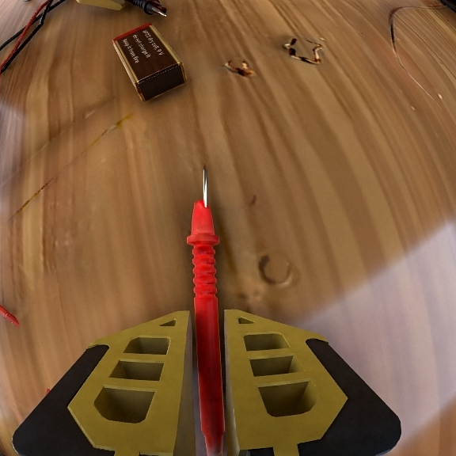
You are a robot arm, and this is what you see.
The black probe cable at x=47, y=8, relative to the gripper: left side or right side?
left

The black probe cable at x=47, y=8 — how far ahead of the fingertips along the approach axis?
158 mm

